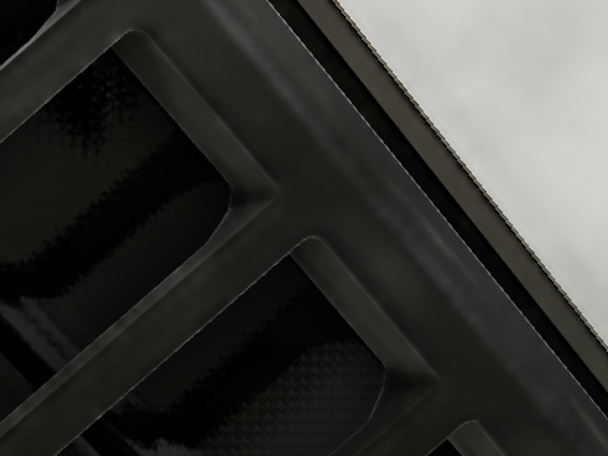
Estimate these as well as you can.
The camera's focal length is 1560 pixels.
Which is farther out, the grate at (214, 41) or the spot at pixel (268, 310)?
spot at pixel (268, 310)

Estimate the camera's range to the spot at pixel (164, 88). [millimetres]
283

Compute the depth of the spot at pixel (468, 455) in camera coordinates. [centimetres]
32.4

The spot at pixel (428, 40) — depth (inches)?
12.7

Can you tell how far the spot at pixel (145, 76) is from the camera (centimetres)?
28.5

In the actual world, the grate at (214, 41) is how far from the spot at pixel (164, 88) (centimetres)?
1.6

